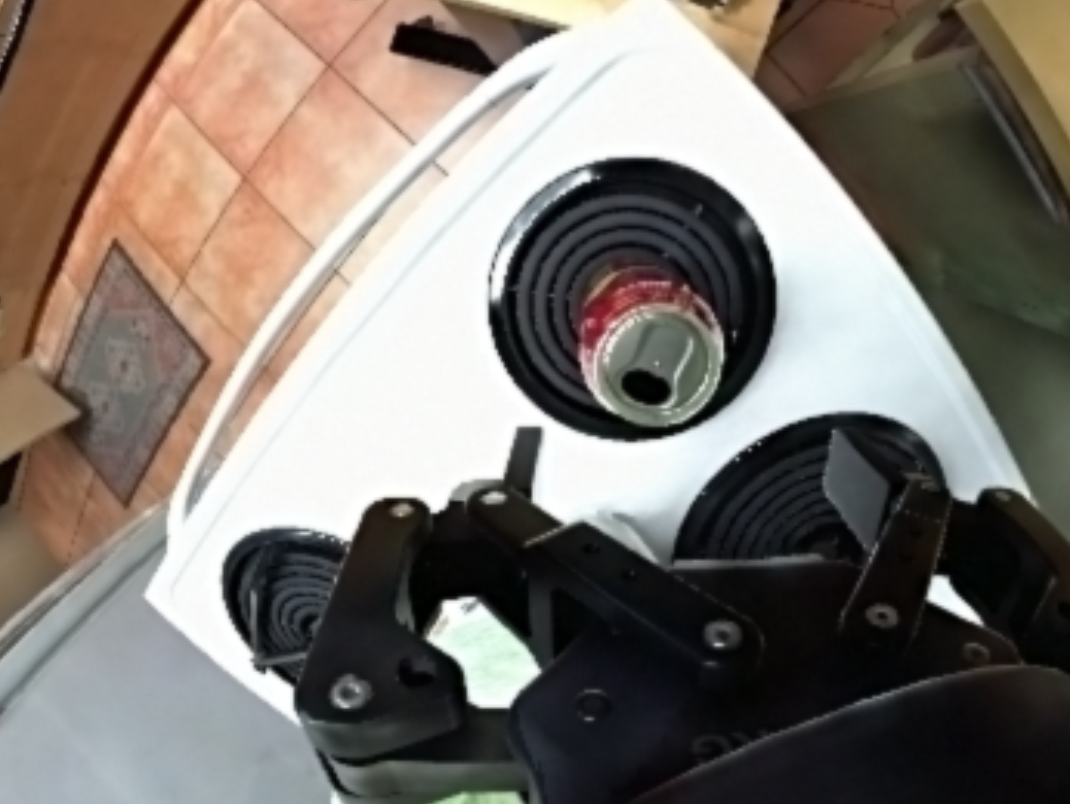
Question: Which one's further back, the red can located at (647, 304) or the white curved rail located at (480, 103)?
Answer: white curved rail

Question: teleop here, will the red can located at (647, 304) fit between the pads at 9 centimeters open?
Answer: yes

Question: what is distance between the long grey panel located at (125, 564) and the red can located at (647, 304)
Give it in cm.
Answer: 90.3

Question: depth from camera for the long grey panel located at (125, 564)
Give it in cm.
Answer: 64.3

